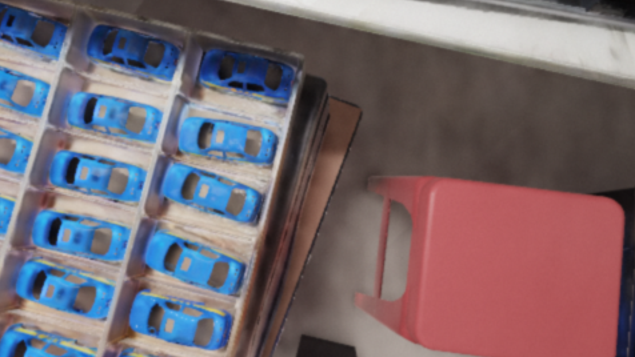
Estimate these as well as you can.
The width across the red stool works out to 0.24 m.
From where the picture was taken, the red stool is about 0.54 m away.
